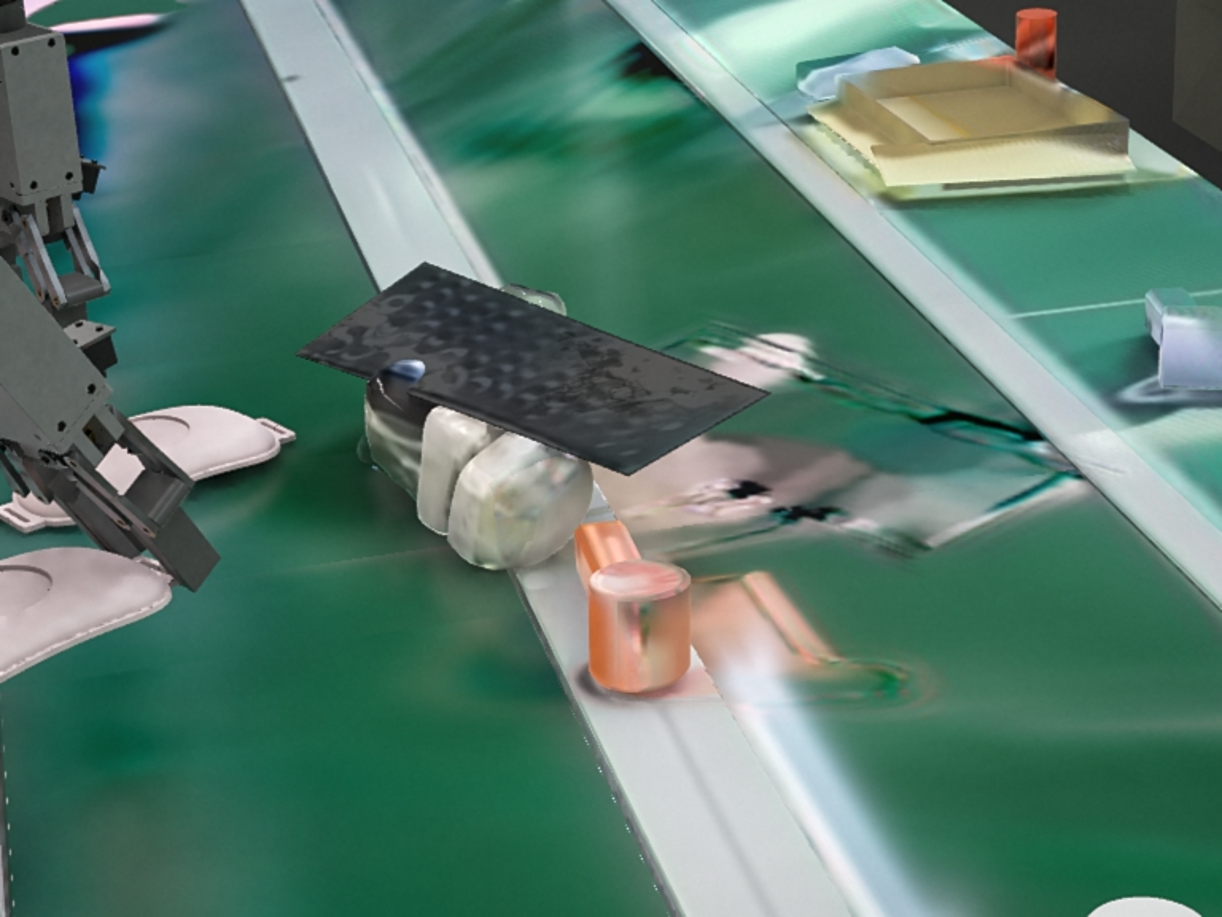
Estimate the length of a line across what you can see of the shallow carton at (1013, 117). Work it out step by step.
Actual span ≈ 24.9 cm
Endpoints: (827, 127), (1115, 112)
Apparent span = √((1115 - 827)² + (127 - 112)²) = 288 px
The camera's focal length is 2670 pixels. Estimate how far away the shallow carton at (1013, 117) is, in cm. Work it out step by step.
Depth = focal length · actual span / apparent span = 2670 · 24.9 / 288 = 230.8 cm
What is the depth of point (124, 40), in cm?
273.6
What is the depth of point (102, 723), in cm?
141.1
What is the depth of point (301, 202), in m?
2.213
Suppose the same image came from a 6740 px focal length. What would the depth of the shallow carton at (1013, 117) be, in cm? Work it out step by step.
Depth = focal length · actual span / apparent span = 6740 · 24.9 / 288 = 582.7 cm
